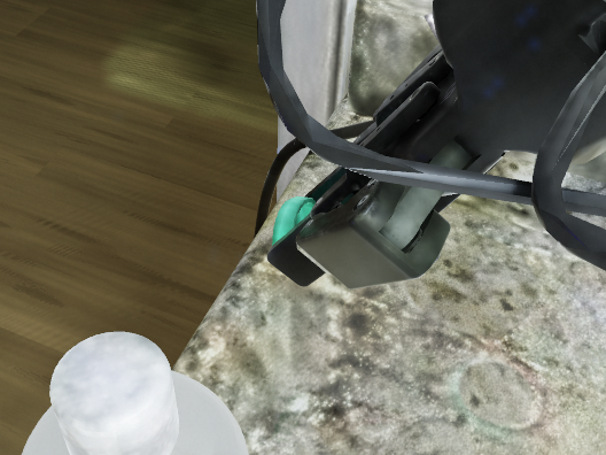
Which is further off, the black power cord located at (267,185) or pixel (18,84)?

pixel (18,84)

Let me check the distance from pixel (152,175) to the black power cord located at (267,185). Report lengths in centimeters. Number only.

121.5

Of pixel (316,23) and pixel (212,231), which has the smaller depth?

pixel (316,23)

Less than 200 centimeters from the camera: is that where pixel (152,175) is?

yes

